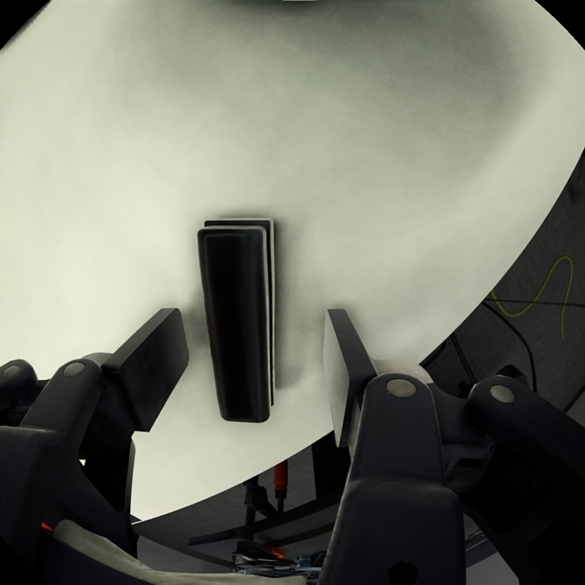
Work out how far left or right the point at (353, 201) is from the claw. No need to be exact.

3 centimetres right

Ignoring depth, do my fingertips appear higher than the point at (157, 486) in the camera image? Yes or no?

yes

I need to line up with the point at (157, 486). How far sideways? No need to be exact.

8 centimetres left

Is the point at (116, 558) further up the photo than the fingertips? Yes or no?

no

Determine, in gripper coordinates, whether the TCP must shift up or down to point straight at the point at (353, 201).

up

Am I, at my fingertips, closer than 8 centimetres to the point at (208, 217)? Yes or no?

yes

